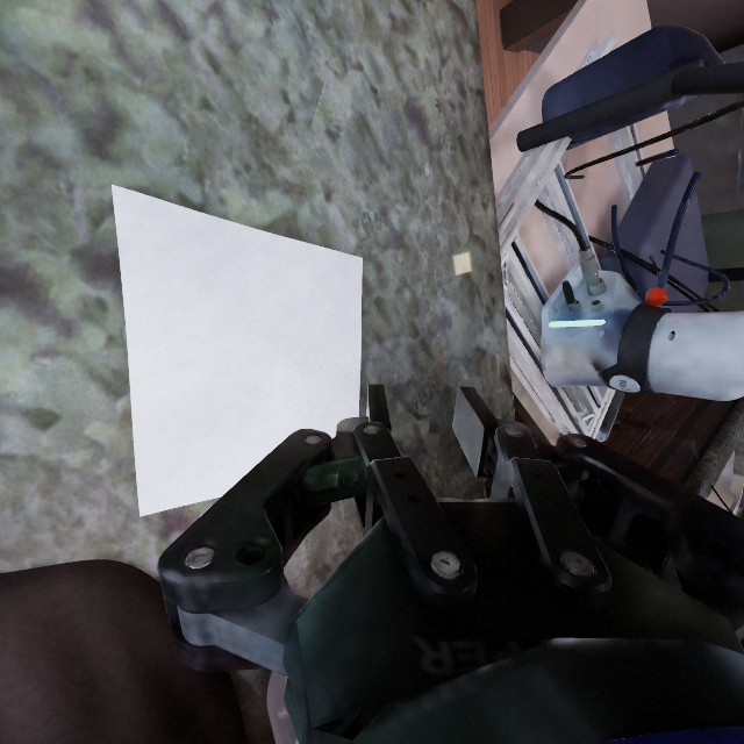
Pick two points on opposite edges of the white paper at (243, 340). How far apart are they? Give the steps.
Real size ≈ 14.9 cm
Endpoints: (127, 350), (361, 330)
Size in the image = √((361 − 127)² + (350 − 330)²) = 235 px
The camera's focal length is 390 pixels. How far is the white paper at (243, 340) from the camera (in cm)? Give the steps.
Depth = focal length × real size / size in the image = 390 × 14.9 / 235 = 24.7 cm
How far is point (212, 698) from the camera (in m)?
0.24
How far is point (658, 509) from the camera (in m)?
0.10
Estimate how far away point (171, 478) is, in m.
0.22
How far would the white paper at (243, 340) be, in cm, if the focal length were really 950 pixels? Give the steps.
Depth = focal length × real size / size in the image = 950 × 14.9 / 235 = 60.2 cm
